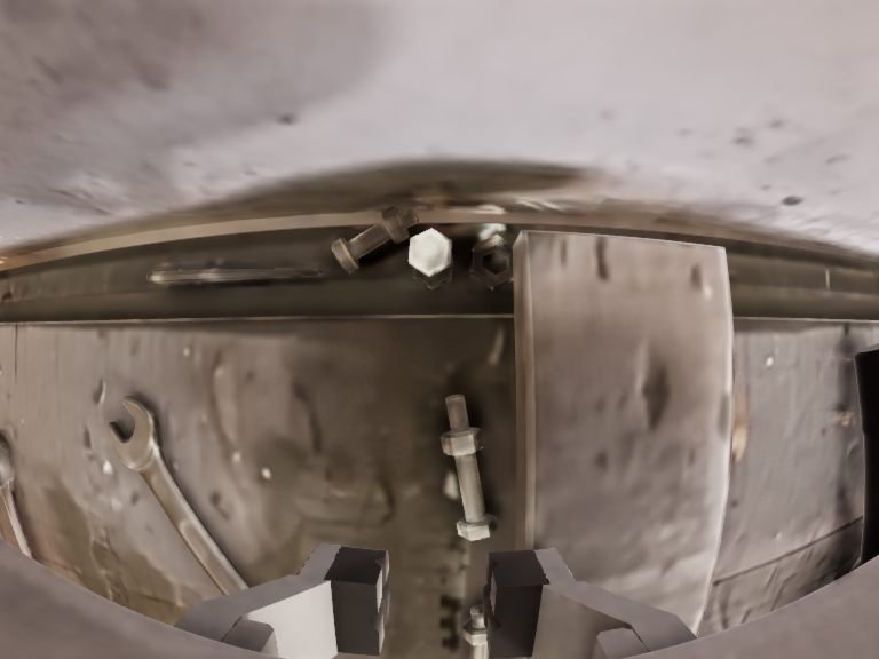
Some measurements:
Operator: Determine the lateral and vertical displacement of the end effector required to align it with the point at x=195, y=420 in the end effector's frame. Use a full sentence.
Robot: It's 8.8 centimeters to the left and 2.4 centimeters up in the gripper's frame.
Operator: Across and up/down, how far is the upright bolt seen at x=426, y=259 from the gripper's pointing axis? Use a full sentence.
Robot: Move the gripper 0.4 centimeters to the left and 7.8 centimeters up.
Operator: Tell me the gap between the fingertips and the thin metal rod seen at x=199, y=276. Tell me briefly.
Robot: Approximately 14.3 centimeters.
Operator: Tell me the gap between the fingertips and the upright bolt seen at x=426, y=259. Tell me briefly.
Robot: Approximately 8.8 centimeters.
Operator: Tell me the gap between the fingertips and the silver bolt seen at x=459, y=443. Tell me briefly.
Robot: Approximately 4.1 centimeters.
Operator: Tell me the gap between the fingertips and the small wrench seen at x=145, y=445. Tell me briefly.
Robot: Approximately 11.7 centimeters.
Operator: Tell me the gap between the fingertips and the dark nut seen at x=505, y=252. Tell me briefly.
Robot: Approximately 10.6 centimeters.
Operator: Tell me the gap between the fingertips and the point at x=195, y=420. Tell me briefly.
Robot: Approximately 10.2 centimeters.
